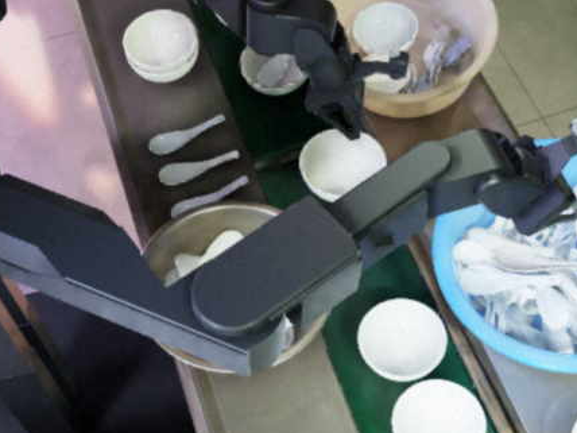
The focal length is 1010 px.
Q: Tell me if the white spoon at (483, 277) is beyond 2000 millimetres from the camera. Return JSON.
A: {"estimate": false}
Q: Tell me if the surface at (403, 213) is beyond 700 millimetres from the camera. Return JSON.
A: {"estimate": true}
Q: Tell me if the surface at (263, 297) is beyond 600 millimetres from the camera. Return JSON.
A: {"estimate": true}
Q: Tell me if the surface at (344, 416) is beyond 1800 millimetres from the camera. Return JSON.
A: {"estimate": false}
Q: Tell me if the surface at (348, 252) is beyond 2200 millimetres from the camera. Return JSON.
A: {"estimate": false}
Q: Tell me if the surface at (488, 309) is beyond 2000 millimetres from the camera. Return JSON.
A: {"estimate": false}
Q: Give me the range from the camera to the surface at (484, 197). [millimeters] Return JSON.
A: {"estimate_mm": 1073}
